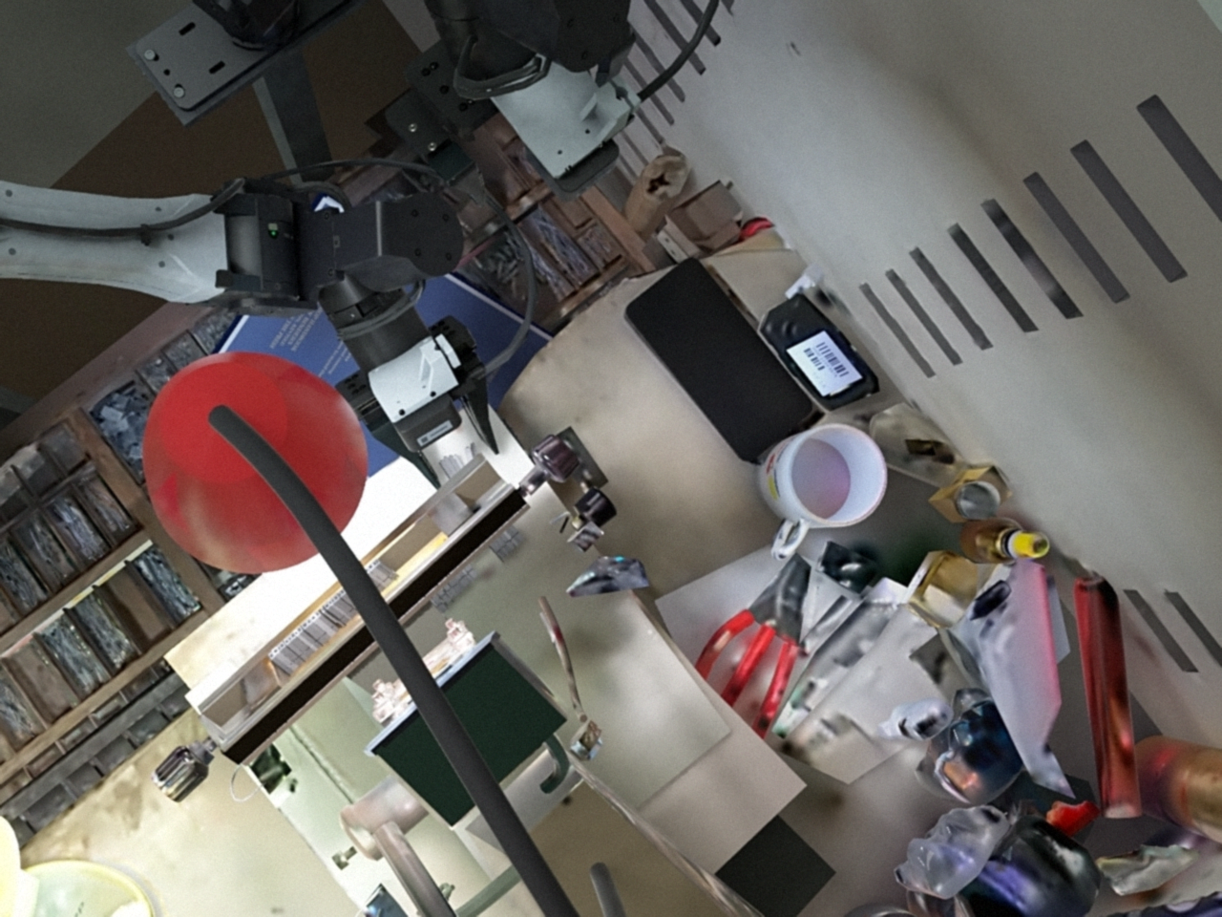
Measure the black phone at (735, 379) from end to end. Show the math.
Actual span ≈ 16.9 cm
Edges: (656, 281), (781, 437)
Apparent span = √((781 - 656)² + (437 - 281)²) = 200 px
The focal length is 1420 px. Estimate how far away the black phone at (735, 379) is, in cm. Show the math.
Depth = focal length · actual span / apparent span = 1420 · 16.9 / 200 = 120.0 cm
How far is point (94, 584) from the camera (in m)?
1.359
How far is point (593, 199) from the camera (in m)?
1.426
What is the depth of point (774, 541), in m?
1.176
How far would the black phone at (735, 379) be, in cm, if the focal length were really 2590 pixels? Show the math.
Depth = focal length · actual span / apparent span = 2590 · 16.9 / 200 = 218.9 cm
